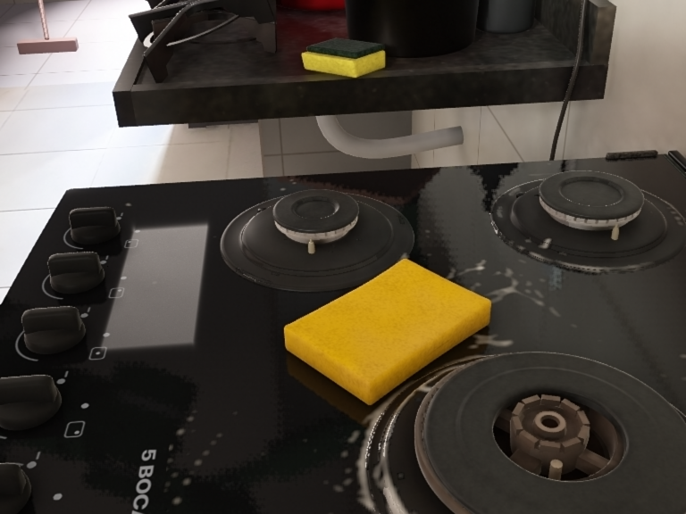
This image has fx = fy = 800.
(1) The yellow sponge at (x=399, y=327): more than 30 centimeters from the lens or not?
Solution: Yes.
(2) What distance is the surface at (x=410, y=432) from the camera at? [centimeters]
Solution: 45.3
(3) depth from camera for the surface at (x=297, y=512)
[centimeters]
Solution: 41.9
(4) Between the black burner cap at (x=598, y=194) and the yellow sponge at (x=399, y=327), what's the distance? [centimeters]
Solution: 23.9
(5) distance camera the surface at (x=474, y=122)
[centimeters]
Solution: 164.9
